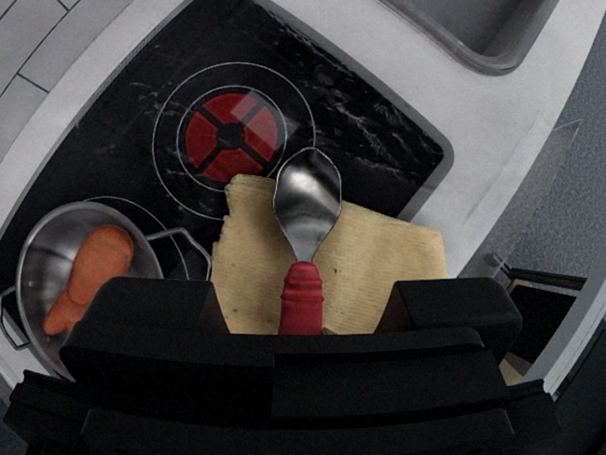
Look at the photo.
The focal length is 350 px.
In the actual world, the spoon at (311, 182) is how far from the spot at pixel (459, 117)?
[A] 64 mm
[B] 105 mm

B

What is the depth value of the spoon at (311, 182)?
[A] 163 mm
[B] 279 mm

A

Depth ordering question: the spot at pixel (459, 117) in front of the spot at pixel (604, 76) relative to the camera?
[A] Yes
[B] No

A

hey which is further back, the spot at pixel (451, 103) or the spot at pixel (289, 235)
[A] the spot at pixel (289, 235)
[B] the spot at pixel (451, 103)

B

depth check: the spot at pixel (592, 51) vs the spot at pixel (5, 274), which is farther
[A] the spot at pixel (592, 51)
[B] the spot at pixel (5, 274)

A

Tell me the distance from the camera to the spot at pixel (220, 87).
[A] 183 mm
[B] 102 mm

A

